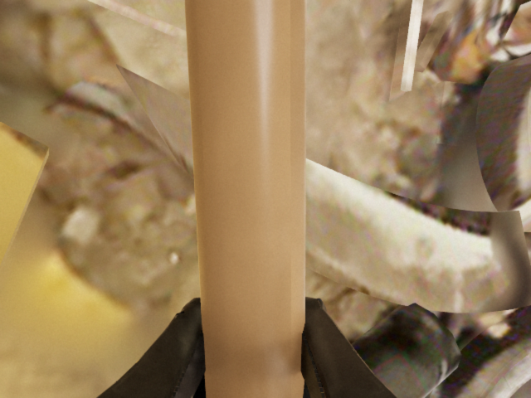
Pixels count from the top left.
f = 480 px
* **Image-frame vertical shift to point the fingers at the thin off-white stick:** up
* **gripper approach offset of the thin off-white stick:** 15cm
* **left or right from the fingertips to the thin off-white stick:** right
